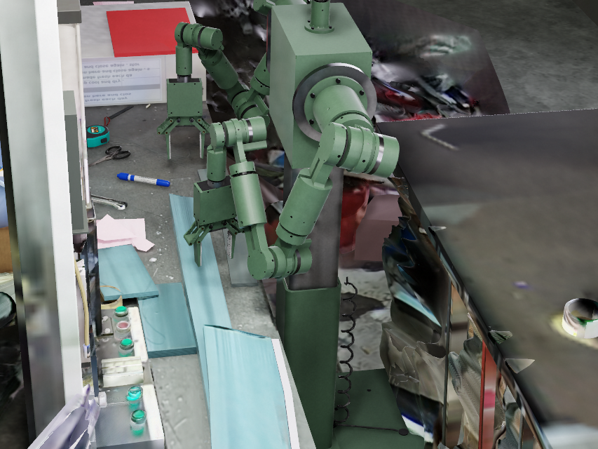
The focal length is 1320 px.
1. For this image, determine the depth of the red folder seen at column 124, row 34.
Roughly 3.97 metres.
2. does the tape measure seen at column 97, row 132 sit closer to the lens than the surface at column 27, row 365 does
No.
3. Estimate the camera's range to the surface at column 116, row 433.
Roughly 2.53 metres.
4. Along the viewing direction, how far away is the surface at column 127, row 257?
Roughly 3.19 metres.
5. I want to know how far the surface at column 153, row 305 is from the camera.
Roughly 3.02 metres.
